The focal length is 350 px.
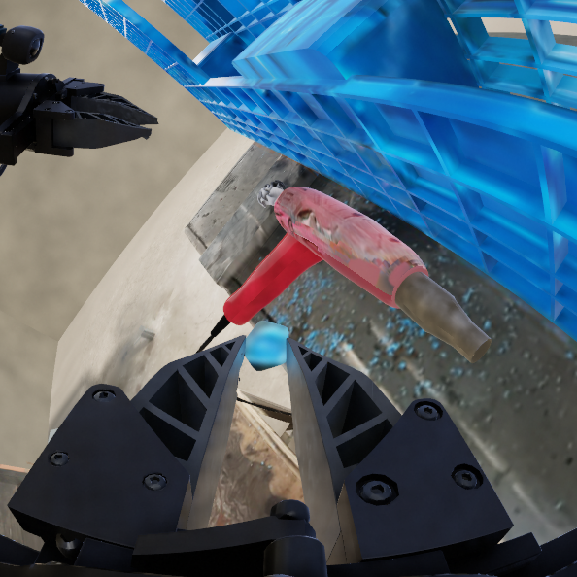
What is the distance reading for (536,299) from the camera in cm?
21.3

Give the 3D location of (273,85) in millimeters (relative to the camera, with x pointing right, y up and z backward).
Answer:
(-11, 179, -275)

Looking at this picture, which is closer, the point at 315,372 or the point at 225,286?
the point at 315,372

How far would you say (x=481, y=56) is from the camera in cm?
20.4

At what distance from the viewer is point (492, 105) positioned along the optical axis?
110 mm

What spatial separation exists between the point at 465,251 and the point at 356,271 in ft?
0.317

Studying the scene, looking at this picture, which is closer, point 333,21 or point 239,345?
point 239,345

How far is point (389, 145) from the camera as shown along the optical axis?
0.221 metres

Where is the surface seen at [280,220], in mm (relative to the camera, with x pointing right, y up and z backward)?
(-9, 78, -398)

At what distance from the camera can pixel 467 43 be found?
0.203 m

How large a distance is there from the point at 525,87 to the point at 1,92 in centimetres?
40.5

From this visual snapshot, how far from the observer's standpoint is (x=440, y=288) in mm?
254

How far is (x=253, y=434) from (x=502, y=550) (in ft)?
2.587

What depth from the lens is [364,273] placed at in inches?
11.45

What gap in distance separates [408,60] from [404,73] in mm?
10

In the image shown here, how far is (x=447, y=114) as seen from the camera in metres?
0.127
